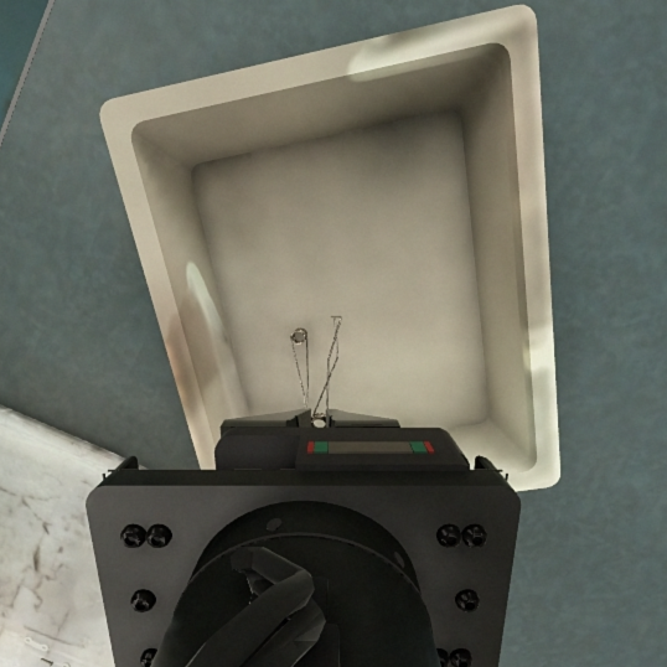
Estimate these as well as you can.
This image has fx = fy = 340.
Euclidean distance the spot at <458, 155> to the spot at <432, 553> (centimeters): 21.5
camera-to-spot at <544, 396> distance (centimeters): 18.3
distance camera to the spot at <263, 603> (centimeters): 3.4
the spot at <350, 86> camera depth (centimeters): 16.5
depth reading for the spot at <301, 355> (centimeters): 23.8
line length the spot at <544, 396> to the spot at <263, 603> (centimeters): 19.2
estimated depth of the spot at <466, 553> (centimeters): 8.1
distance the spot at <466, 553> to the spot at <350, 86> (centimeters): 19.3
